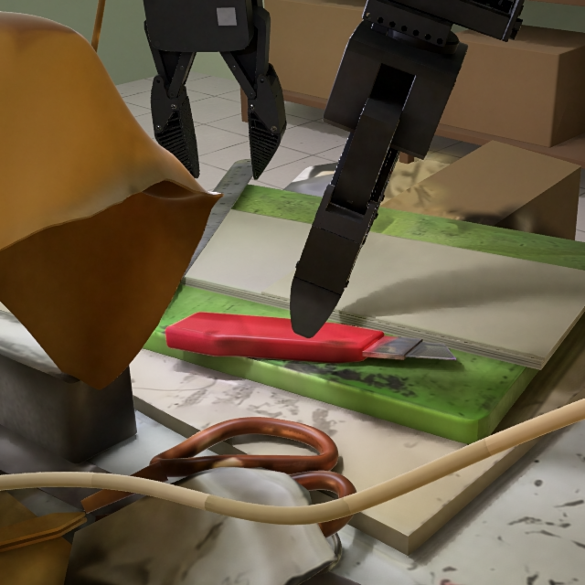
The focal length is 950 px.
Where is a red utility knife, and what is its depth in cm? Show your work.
Location: (339, 345)
Edges: (165, 330), (451, 352)
Span in pixels = √((451 - 165)² + (352 - 330)²) = 287 px
Real span ≈ 17.0 cm
Distance from the camera = focal length · real span / span in pixels = 950 · 17.0 / 287 = 56.3 cm
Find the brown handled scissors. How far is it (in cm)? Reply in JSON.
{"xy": [180, 465], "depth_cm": 47.6}
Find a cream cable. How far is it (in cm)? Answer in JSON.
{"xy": [416, 476], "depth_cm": 22.4}
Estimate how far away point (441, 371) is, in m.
0.543
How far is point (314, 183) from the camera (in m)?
1.996
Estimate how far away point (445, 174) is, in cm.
208.0
